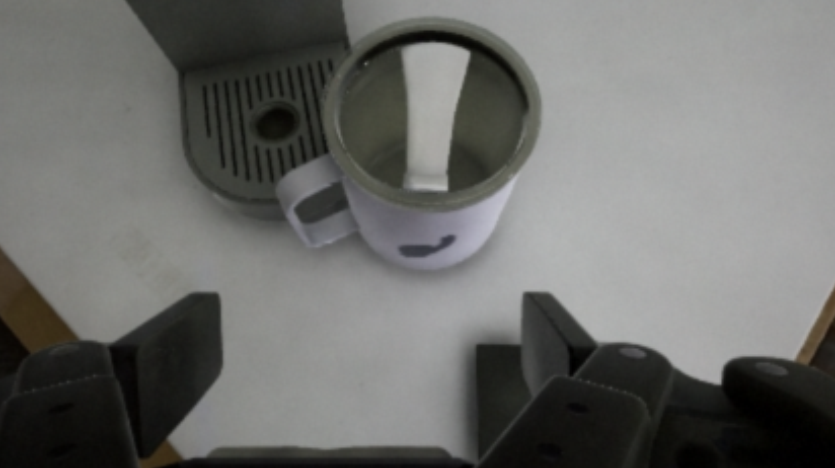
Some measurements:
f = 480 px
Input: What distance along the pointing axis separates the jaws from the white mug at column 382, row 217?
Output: roughly 3.0 inches
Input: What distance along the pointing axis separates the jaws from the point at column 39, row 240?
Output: roughly 6.0 inches
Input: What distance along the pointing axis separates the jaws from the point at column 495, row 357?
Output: roughly 4.1 inches
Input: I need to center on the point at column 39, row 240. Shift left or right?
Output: left
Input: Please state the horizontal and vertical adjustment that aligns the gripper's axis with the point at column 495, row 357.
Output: 2.1 inches right, 2.3 inches down
